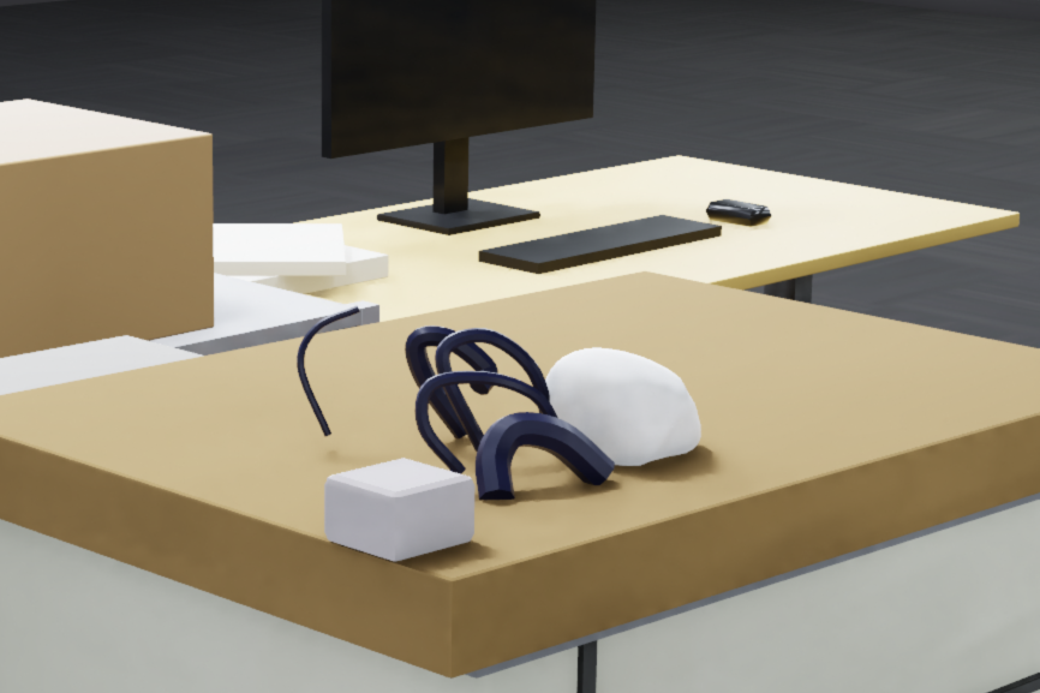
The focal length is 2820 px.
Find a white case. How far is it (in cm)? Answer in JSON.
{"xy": [390, 491], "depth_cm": 100.7}
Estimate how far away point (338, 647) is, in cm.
107.6
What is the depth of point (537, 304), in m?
1.444
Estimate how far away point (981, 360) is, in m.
1.330
